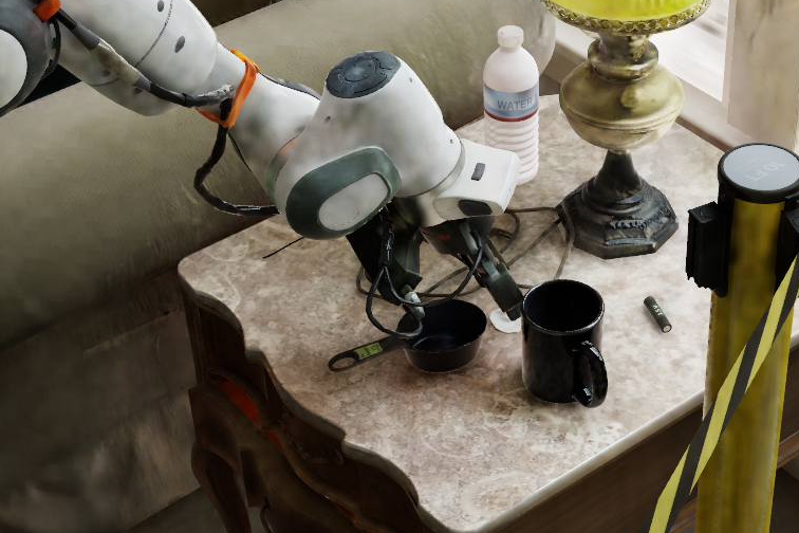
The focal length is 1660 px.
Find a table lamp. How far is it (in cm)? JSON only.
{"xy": [628, 88], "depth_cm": 174.6}
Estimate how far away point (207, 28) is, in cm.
139.0
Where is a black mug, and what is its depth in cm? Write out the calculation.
Position in the image: (570, 307)
Opposite edges: (561, 279), (565, 403)
Span in pixels = √((565 - 561)² + (403 - 279)²) = 124 px
Real span ≈ 12.5 cm
Depth = focal length × real span / span in pixels = 1660 × 12.5 / 124 = 167.3 cm
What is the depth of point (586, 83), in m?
1.767
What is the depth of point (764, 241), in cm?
118.3
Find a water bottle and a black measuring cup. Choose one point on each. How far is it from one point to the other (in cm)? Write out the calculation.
Water bottle: pixel (508, 132), depth ≈ 191.1 cm
Black measuring cup: pixel (460, 346), depth ≈ 174.0 cm
Difference in the image plane ≈ 24.4 cm
Depth difference = 191.1 - 174.0 = 17.1 cm
Total distance = √(difference in the image plane² + depth difference²) = √(24.4² + 17.1²) = 29.8 cm
